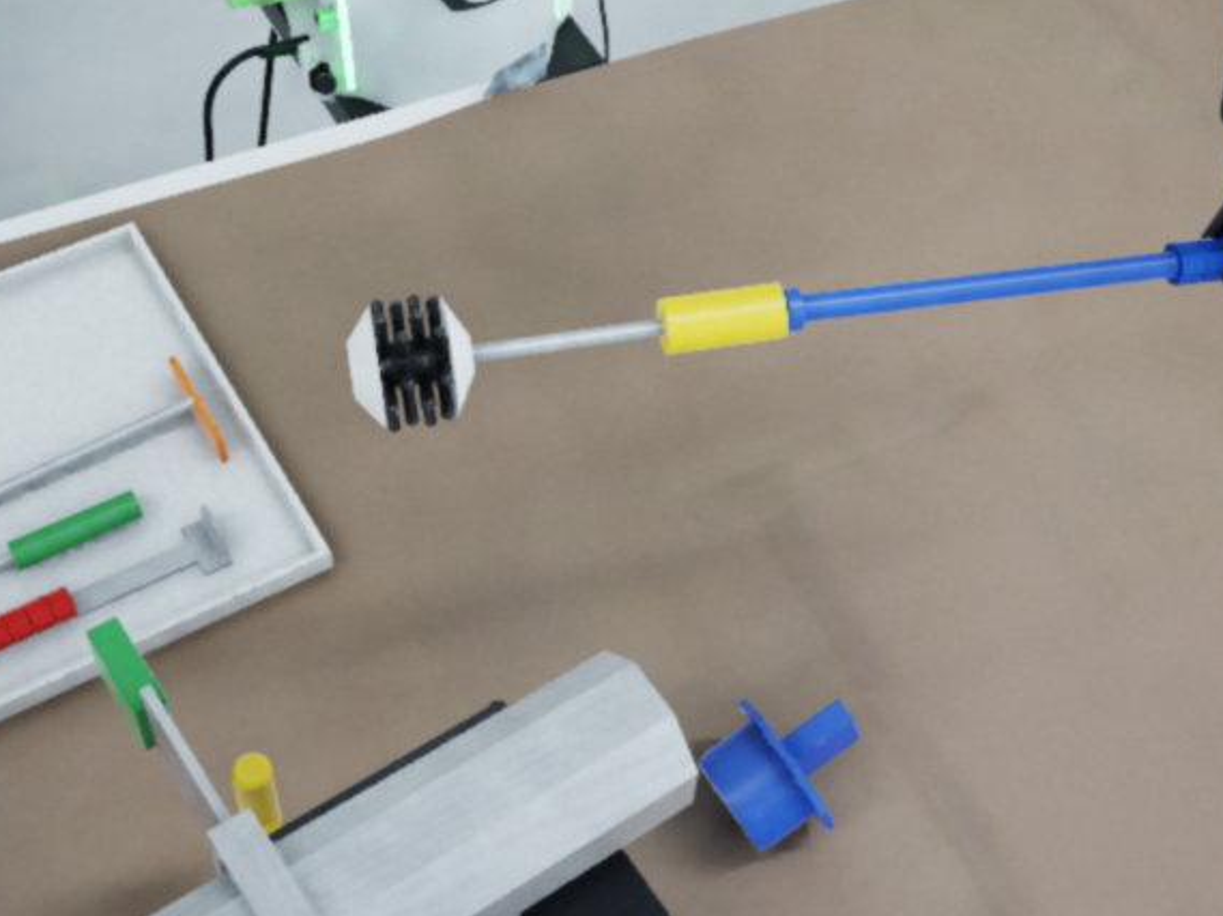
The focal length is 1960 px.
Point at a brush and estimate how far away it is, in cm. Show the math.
Position in the image: (387, 362)
Endpoints: (350, 371), (786, 308)
Span in the image = sqrt((786 - 350)^2 + (371 - 308)^2) = 441 px
Actual span ≈ 15.5 cm
Distance from the camera = focal length * actual span / span in the image = 1960 * 15.5 / 441 = 68.9 cm
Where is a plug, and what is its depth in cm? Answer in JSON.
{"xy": [753, 755], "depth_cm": 82.9}
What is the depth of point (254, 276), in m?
1.03
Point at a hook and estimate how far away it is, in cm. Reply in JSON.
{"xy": [74, 532], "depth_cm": 90.6}
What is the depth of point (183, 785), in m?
0.69
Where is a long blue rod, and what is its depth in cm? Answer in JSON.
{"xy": [1217, 261], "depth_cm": 74.4}
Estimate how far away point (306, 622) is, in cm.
90.8
